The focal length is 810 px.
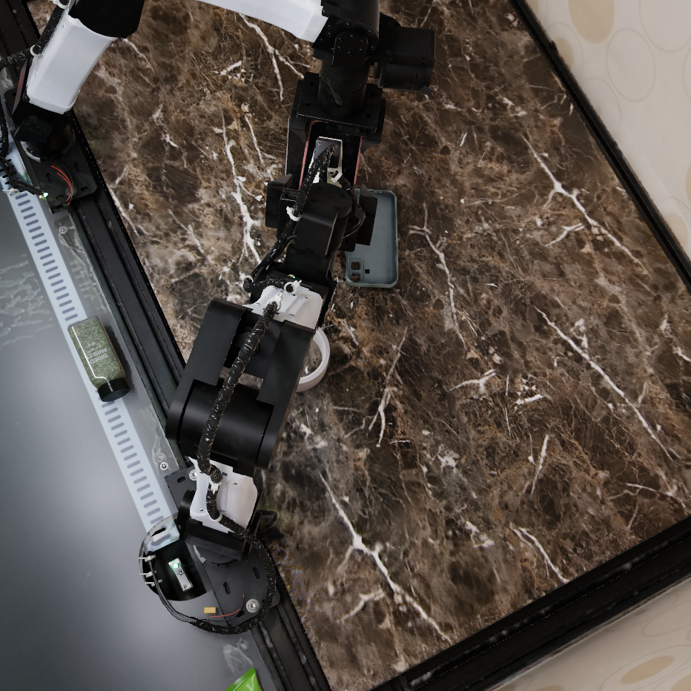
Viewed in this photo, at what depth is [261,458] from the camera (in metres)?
0.662

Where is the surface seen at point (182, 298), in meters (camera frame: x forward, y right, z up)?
(1.114, -0.225, 0.065)

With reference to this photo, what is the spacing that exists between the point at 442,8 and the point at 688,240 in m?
0.531

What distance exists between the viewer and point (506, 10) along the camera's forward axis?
4.275ft

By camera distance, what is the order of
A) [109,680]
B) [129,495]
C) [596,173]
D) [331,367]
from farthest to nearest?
[596,173] > [331,367] > [129,495] > [109,680]

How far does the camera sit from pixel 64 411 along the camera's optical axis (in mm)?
1049

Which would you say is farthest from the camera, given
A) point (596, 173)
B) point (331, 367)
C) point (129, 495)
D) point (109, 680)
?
point (596, 173)

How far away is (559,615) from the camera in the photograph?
3.523ft

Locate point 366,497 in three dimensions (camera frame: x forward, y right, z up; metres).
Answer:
(1.052, 0.028, -0.198)

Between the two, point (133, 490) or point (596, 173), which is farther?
point (596, 173)

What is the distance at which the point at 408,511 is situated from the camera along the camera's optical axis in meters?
1.051

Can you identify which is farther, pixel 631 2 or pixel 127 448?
pixel 631 2

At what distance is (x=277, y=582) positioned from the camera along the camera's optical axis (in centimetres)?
101.2

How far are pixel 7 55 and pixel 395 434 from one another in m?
0.800

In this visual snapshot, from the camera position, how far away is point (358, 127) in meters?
1.016

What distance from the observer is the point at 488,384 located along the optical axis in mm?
1111

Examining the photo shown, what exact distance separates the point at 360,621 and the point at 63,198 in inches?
27.34

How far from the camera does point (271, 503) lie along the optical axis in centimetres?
104.0

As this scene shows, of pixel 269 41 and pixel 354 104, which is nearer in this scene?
pixel 354 104

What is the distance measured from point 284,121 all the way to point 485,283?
1.264ft

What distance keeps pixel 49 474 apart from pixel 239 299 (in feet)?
1.103

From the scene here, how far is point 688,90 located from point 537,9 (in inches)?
13.53

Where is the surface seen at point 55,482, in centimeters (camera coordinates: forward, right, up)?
(102.2, -36.6, -17.3)
